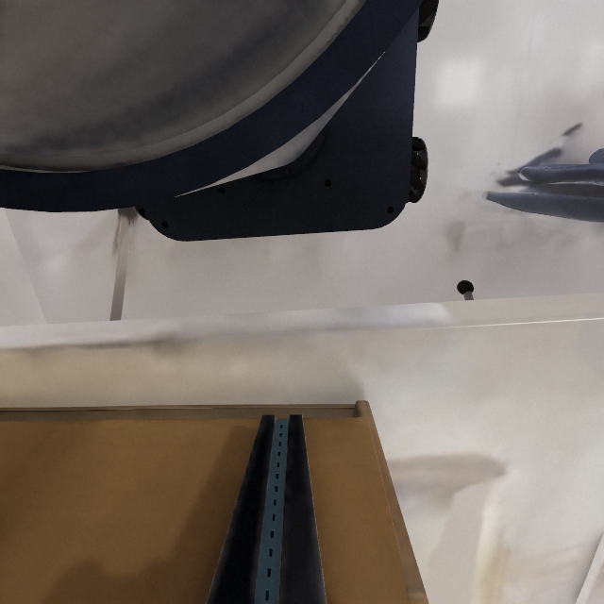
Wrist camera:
Question: In this image, is point column 375, row 215 over 50 centimetres away from the camera?
Answer: Yes

Question: Distance between point column 303, row 177 and point column 312, row 535 please
Answer: 58.9 centimetres

Question: From this vantage point, how far off is point column 96, row 534?
Answer: 10.7 centimetres

Question: How much further from the lens than point column 312, row 535 is point column 570, row 197?
Answer: 52.8 centimetres

Question: Does point column 314, row 484 appear closer to the camera than point column 303, row 177 in this picture?
Answer: Yes

Question: Depth reading at point column 176, row 194?
Answer: 6.4 centimetres

Question: How far is point column 176, row 194 located from point column 314, row 484?
Answer: 10.6 centimetres

